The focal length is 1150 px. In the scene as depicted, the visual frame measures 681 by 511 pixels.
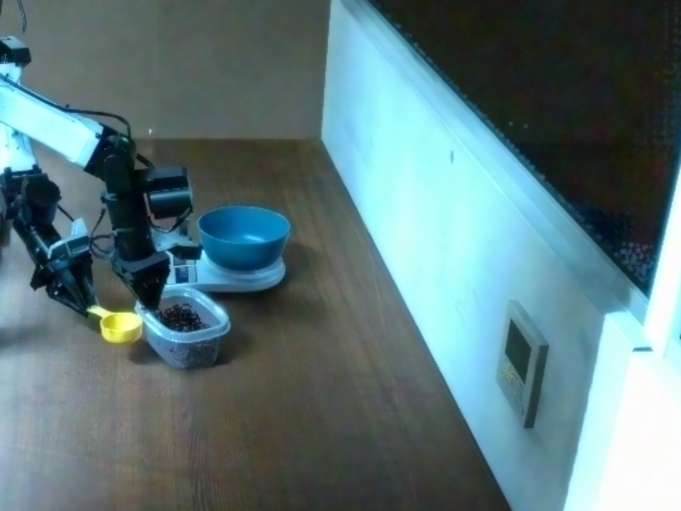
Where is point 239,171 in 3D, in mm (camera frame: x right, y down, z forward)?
(-229, -190, 2604)

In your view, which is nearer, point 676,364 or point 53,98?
point 676,364

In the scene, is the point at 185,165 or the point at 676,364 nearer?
the point at 676,364

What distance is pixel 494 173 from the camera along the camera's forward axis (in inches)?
64.50

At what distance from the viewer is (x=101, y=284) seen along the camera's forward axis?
6.690 ft

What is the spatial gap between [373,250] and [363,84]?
1.182 ft

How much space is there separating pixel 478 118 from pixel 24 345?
31.39 inches

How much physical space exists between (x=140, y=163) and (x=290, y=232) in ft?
1.606

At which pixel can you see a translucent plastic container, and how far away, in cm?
(192, 350), 177.0 cm

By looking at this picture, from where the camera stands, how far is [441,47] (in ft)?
6.500

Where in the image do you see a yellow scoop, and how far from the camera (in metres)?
(130,329), 1.734 metres

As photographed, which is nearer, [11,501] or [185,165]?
[11,501]

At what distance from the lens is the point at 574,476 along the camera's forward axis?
1337 millimetres

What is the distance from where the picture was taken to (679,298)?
1162 millimetres

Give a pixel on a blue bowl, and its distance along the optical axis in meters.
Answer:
(219, 234), 2.134 meters

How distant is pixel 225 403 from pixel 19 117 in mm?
515

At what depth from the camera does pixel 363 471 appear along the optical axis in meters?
1.586

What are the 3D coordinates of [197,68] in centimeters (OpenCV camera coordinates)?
(-33.7, -44.1, 272.1)

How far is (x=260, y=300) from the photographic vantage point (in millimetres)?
2030

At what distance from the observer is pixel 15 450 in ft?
5.105
